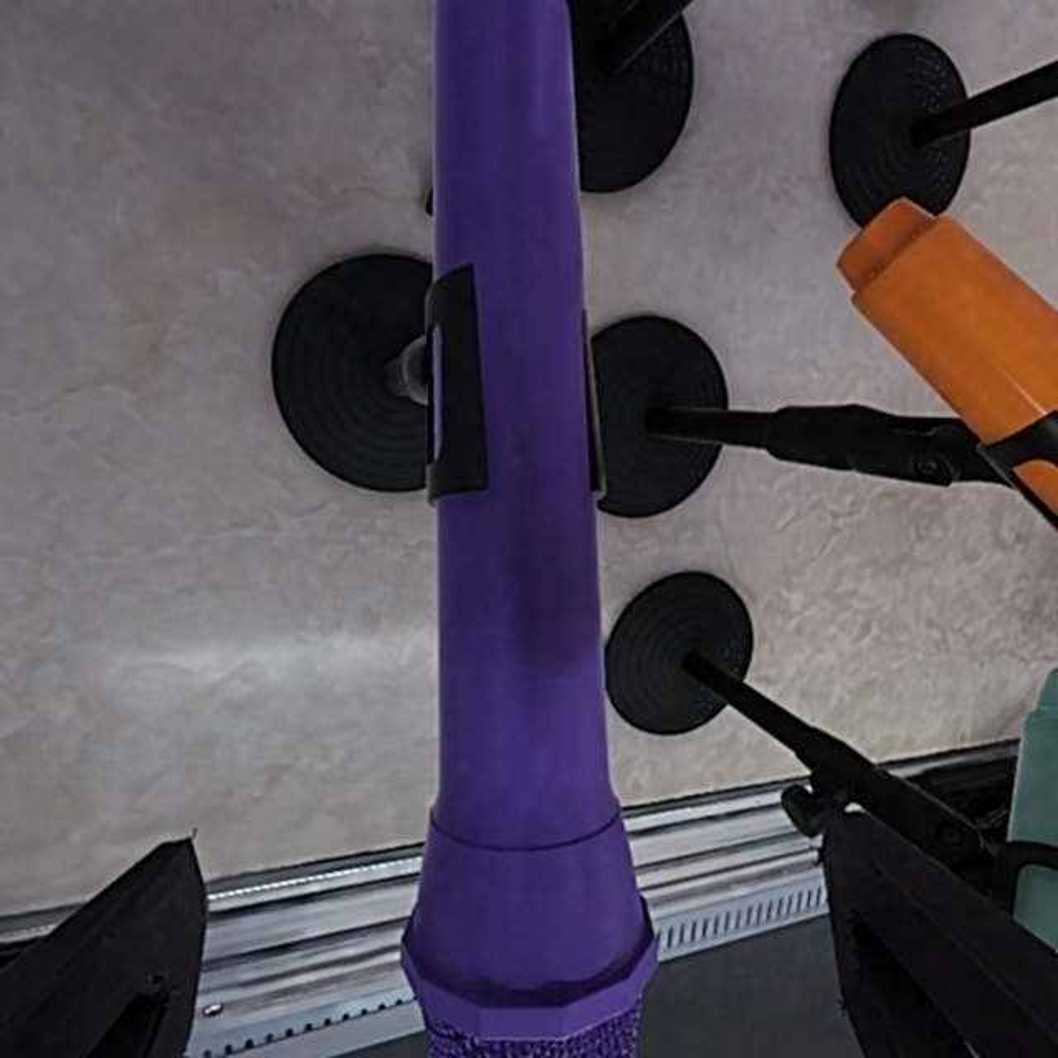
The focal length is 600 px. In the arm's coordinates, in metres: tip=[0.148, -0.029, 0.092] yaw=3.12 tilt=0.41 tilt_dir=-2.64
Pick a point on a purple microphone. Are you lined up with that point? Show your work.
Purple microphone: pixel (526, 822)
Where the gripper would land: (487, 795)
Offset right in the picture ≈ 0.005 m
Offset up in the picture ≈ -0.003 m
Picture right, in the arm's axes = (cos(yaw), sin(yaw)) = (cos(3.12), sin(3.12)) = (-1.000, 0.022)
Picture up, in the arm's axes = (-sin(yaw), cos(yaw)) = (-0.022, -1.000)
Move = offset right · picture right + offset up · picture up = 0.005 · (-1.000, 0.022) + (-0.003) · (-0.022, -1.000) = (-0.005, 0.003) m
New position = tip + move = (0.148, -0.029) + (-0.005, 0.003) = (0.143, -0.026) m
Distance to move = √((-0.005)² + 0.003²) = 0.006 m
Lined up (within 0.02 m)? 0.006 < 0.02, so yes
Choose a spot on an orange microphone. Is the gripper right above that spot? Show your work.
Orange microphone: pixel (941, 313)
Where the gripper would land: (487, 795)
Offset right in the picture ≈ 0.134 m
Offset up in the picture ≈ 0.084 m
Picture right, in the arm's axes = (cos(yaw), sin(yaw)) = (cos(3.12), sin(3.12)) = (-1.000, 0.022)
Picture up, in the arm's axes = (-sin(yaw), cos(yaw)) = (-0.022, -1.000)
Move = offset right · picture right + offset up · picture up = 0.134 · (-1.000, 0.022) + 0.084 · (-0.022, -1.000) = (-0.136, -0.081) m
New position = tip + move = (0.148, -0.029) + (-0.136, -0.081) = (0.012, -0.110) m
Distance to move = √((-0.136)² + (-0.081)²) = 0.158 m
Lined up (within 0.02 m)? 0.158 ≥ 0.02, so no
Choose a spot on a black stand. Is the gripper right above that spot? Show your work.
Black stand: pixel (354, 346)
Where the gripper would land: (487, 795)
Offset right in the picture ≈ 0.008 m (measured in the arm's xy plane; from this camera angle, the point appears left of the landing spot)
Offset up in the picture ≈ 0.090 m
Picture right, in the arm's axes = (cos(yaw), sin(yaw)) = (cos(3.12), sin(3.12)) = (-1.000, 0.022)
Picture up, in the arm's axes = (-sin(yaw), cos(yaw)) = (-0.022, -1.000)
Move = offset right · picture right + offset up · picture up = 0.008 · (-1.000, 0.022) + 0.090 · (-0.022, -1.000) = (-0.010, -0.090) m
New position = tip + move = (0.148, -0.029) + (-0.010, -0.090) = (0.138, -0.119) m
Distance to move = √((-0.010)² + (-0.090)²) = 0.091 m
Lined up (within 0.02 m)? 0.091 ≥ 0.02, so no
